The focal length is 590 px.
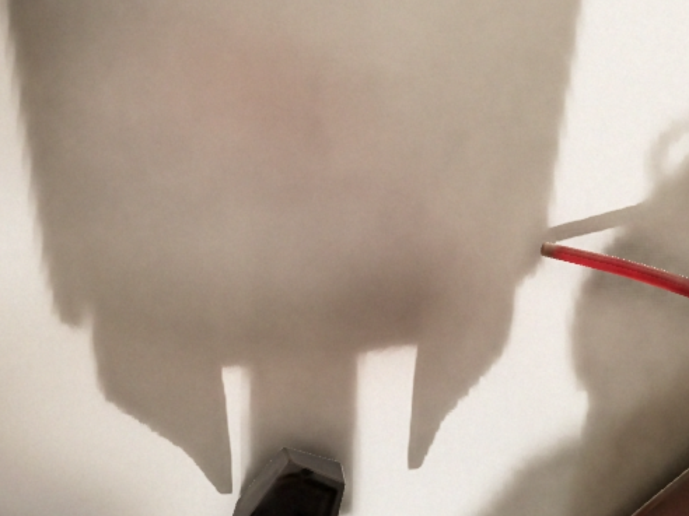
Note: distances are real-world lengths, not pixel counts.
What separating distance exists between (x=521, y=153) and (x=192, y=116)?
0.226ft

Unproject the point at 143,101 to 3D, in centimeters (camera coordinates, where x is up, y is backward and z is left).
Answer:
(3.0, -11.3, 3.9)

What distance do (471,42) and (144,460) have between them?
118mm

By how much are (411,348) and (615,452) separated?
6.8 centimetres

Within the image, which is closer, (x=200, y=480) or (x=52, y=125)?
(x=52, y=125)

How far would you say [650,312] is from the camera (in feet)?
0.488

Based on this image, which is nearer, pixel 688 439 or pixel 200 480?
pixel 200 480

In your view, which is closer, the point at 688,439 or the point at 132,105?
the point at 132,105

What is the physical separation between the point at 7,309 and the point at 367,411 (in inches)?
3.33

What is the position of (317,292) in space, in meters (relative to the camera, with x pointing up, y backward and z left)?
(-0.008, -0.132, 0.006)

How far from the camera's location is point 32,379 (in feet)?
0.413

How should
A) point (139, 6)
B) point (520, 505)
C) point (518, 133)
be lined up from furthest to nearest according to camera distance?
1. point (520, 505)
2. point (518, 133)
3. point (139, 6)

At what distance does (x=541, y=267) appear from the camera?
14.0 cm

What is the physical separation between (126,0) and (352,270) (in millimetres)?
69

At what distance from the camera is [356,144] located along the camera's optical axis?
12.3cm

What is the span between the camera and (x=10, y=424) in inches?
5.06

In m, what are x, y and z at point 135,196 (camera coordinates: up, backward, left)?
(0.012, -0.118, 0.042)

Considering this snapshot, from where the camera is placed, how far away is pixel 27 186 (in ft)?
0.372

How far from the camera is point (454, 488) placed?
0.513 feet

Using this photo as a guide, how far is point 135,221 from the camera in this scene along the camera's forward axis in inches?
4.70

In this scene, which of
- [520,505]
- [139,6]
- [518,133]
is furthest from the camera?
[520,505]

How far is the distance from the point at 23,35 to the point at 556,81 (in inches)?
4.08

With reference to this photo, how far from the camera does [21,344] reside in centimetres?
12.3
